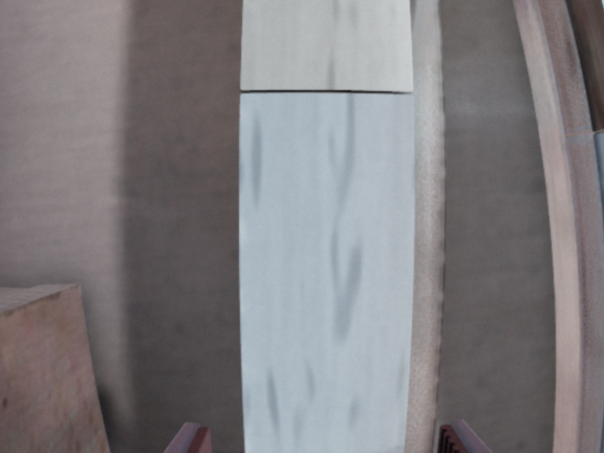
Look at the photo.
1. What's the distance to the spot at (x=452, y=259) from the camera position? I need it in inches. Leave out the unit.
7.0
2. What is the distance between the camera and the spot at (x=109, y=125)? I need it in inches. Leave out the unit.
6.9
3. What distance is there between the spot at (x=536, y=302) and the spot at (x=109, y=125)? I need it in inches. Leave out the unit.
7.3
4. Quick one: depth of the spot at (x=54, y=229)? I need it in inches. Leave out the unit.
7.0
